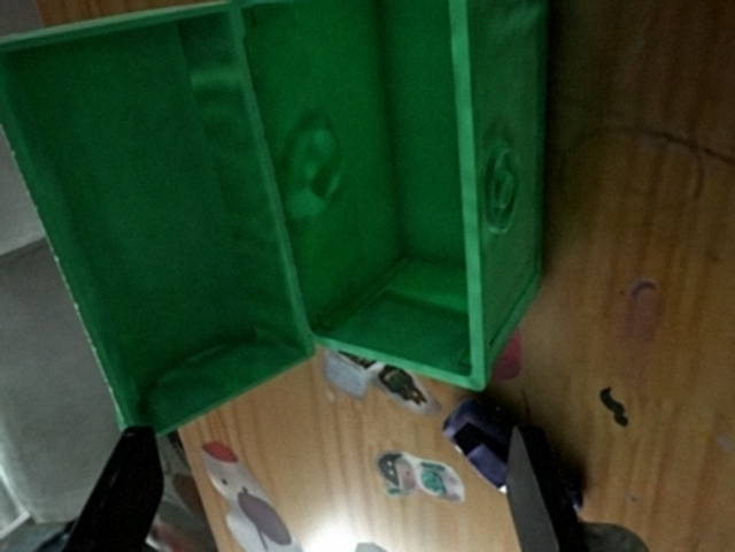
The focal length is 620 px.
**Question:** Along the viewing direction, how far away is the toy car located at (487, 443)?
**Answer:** I'd say 30.0 cm.

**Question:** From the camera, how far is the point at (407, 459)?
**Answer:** I'd say 37.0 cm.

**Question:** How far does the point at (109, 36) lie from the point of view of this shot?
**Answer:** Estimated at 19.2 cm.

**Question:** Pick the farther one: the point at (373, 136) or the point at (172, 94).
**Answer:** Looks like the point at (373, 136).

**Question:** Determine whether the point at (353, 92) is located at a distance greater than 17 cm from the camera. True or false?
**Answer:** True

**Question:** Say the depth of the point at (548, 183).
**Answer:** I'd estimate 24.2 cm.

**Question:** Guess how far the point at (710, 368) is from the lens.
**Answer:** It's 24.1 cm away.

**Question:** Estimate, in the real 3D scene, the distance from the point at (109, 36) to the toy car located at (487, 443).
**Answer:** I get 23.4 cm.

